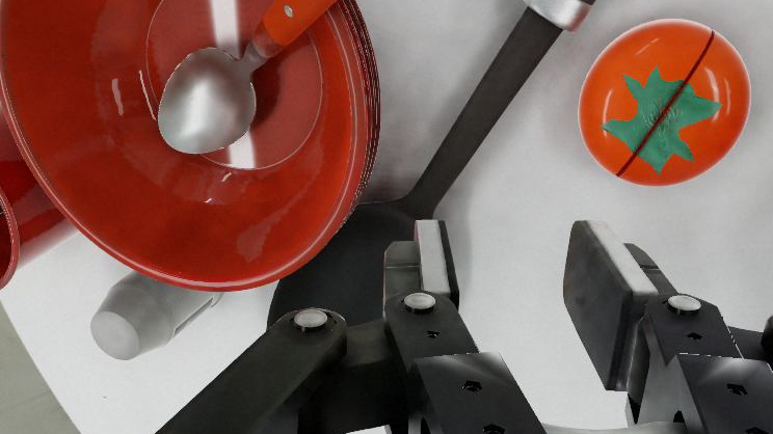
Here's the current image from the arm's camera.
- Are you pointing at the toy tomato at <693, 138> closely enough that the miss is under 40 millimeters? (yes/no)
- No
- Are you pointing at the red-handled spoon at <196, 101> closely enough that the miss is under 51 millimeters? (yes/no)
- No
- Are you pointing at the spot at pixel <577, 140> closely enough that the miss is under 28 millimeters? (yes/no)
- No
- Are you pointing at the spot at pixel <526, 196> closely enough that the miss is under 33 millimeters? (yes/no)
- No
